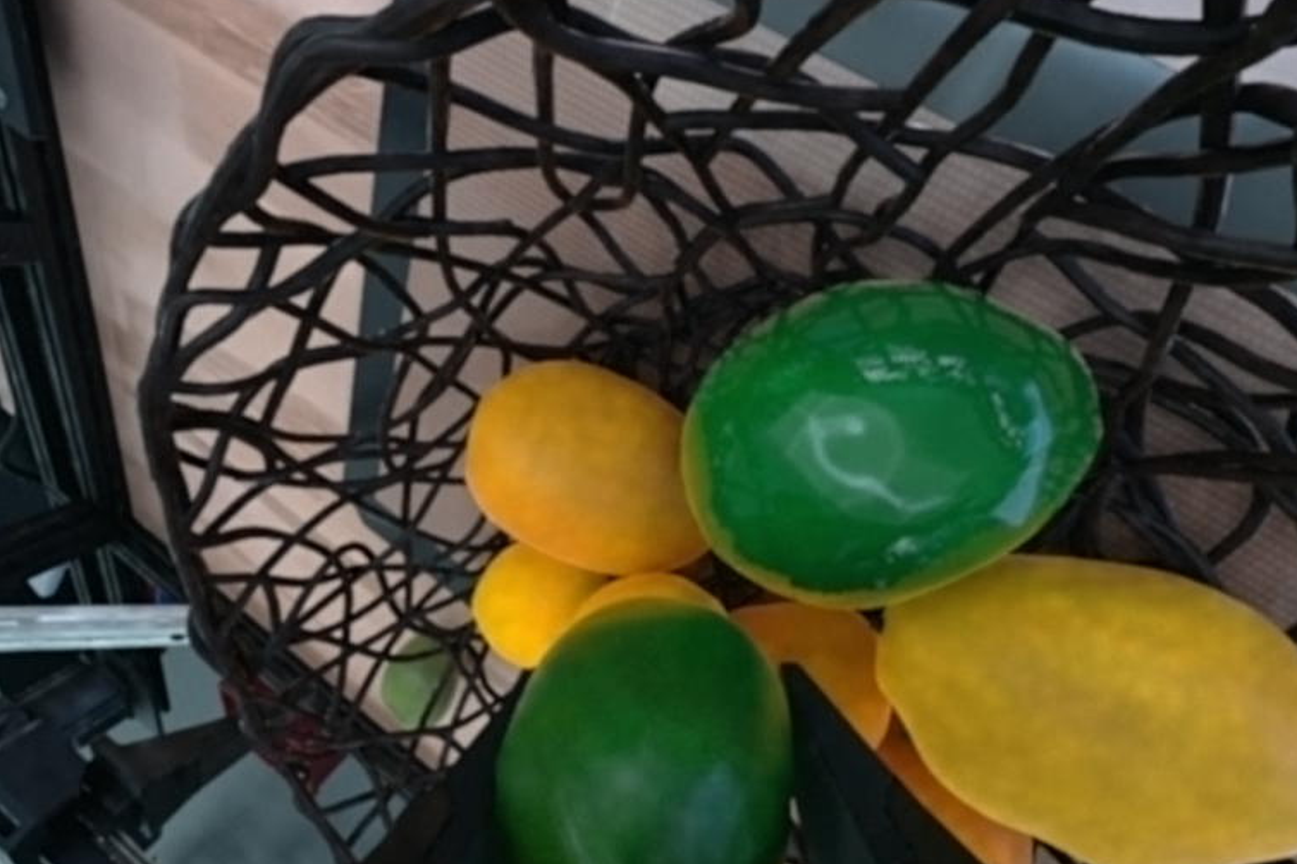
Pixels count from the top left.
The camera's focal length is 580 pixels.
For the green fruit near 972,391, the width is eight centimetres.
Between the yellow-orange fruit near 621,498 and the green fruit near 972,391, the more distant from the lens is the yellow-orange fruit.
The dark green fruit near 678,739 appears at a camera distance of nine centimetres.
